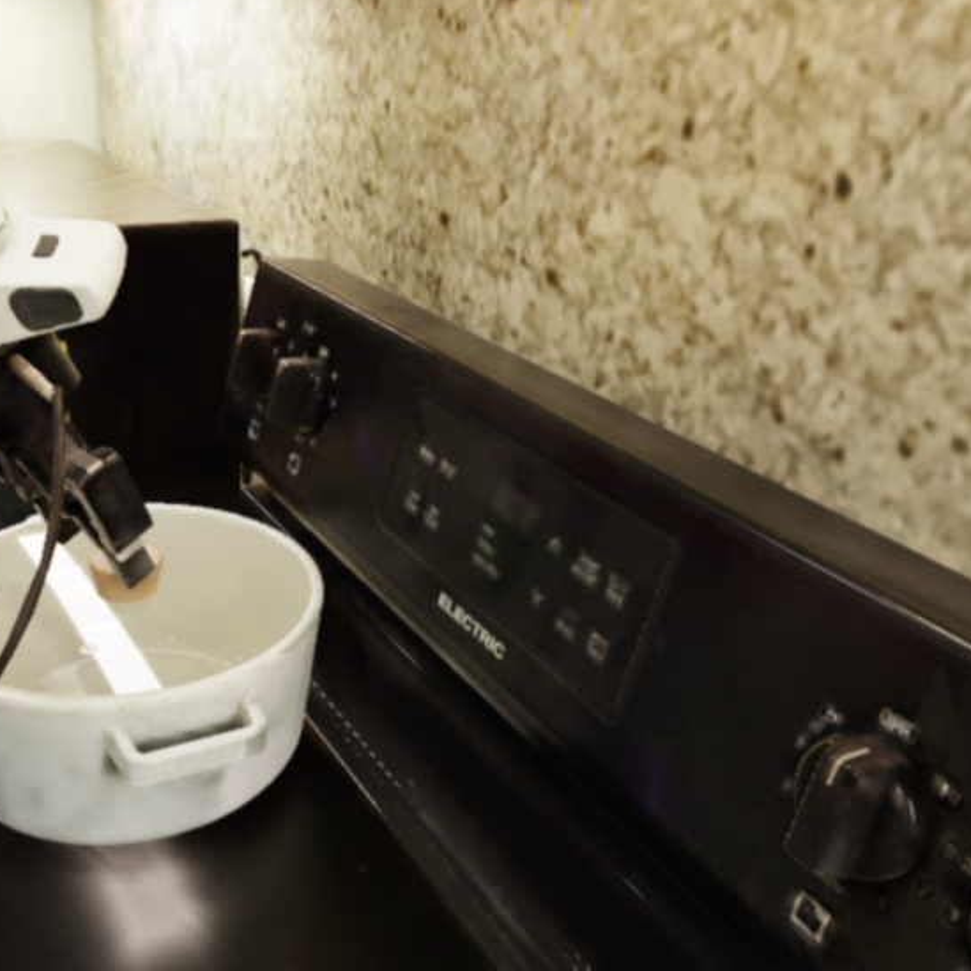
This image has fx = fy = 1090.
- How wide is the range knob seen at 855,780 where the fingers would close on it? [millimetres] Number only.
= 48
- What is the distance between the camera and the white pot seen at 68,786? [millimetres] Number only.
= 598
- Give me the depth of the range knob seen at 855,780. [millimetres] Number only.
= 368
